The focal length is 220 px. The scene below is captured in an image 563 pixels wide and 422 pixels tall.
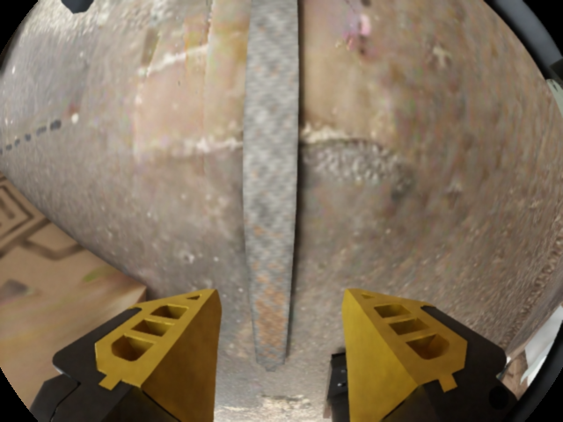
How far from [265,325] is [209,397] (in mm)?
83

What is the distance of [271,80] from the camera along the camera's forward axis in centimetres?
8.2

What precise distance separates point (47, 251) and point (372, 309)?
0.206 metres

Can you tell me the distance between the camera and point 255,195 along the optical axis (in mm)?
102

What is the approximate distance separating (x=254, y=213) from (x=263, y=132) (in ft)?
0.125

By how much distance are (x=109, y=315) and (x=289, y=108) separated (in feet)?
0.511

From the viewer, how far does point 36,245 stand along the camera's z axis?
0.302 ft

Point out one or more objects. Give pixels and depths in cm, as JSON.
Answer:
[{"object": "grey metal file", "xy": [268, 200], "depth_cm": 10.3}]

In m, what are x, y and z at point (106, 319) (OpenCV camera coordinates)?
(-0.108, 0.067, 0.095)

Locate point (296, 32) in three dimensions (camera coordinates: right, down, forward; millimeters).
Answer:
(6, -76, 73)

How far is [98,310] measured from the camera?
9.6 centimetres

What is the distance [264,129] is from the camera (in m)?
0.090

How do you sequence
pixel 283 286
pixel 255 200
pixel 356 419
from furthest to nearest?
pixel 283 286
pixel 255 200
pixel 356 419

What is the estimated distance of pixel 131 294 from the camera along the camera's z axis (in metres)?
0.121

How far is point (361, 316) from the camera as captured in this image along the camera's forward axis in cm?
6.5

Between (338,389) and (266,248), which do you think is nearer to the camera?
(266,248)

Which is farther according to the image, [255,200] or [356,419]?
[255,200]

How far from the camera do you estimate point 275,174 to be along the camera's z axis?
9.8 cm
